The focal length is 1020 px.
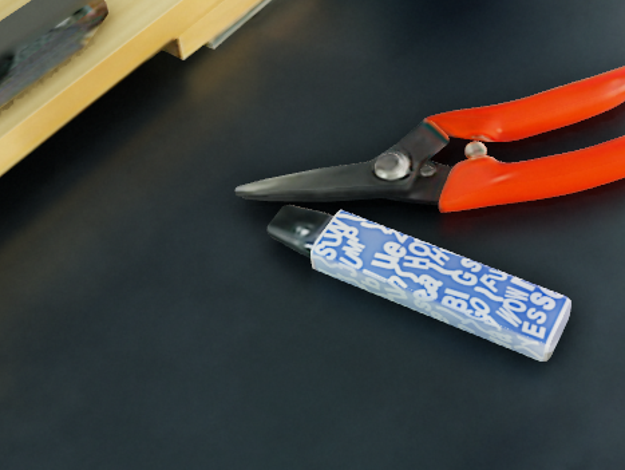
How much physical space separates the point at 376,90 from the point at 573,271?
11.7 centimetres

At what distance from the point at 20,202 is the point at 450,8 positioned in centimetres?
19.5

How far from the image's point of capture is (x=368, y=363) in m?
0.336

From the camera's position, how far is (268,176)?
15.42 inches

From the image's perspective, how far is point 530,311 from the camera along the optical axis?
327mm

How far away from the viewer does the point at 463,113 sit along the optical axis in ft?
1.263

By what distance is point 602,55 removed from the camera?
42.0 centimetres

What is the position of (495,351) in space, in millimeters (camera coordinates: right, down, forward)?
(60, 38, 334)

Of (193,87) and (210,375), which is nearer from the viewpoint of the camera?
(210,375)

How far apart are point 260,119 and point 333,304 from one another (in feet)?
0.313

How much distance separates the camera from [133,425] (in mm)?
331

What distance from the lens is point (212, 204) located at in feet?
1.263

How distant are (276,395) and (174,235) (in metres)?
0.078

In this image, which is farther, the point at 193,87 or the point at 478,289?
the point at 193,87

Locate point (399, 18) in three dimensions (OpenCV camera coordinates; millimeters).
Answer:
(38, -95, 445)

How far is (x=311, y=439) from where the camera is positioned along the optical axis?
321 millimetres
